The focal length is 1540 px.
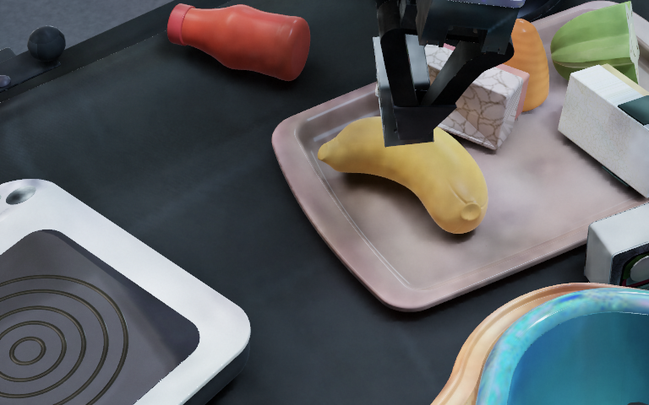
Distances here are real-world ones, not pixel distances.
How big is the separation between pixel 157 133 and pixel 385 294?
0.177m

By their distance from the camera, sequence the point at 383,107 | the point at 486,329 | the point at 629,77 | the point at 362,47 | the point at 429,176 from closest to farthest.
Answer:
the point at 486,329 → the point at 383,107 → the point at 429,176 → the point at 629,77 → the point at 362,47

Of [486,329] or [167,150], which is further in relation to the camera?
[167,150]

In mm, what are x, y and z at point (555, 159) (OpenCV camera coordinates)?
(117, -22, 779)

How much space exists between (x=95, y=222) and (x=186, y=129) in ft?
0.350

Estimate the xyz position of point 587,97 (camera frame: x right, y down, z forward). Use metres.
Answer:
(0.130, -0.052, 0.760)

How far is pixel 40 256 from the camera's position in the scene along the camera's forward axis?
28.22 inches

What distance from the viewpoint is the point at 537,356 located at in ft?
1.781

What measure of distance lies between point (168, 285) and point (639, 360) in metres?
0.234

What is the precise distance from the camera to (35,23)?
2119 mm

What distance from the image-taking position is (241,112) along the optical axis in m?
0.825

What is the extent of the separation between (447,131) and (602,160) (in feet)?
0.265

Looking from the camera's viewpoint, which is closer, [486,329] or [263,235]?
[486,329]

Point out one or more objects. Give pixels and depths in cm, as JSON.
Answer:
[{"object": "yellow banana toy", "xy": [446, 191], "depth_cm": 72.8}]

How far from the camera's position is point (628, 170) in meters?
0.749

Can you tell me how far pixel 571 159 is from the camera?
2.550 feet

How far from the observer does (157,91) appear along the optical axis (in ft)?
2.762

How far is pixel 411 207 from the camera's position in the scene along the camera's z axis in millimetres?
762
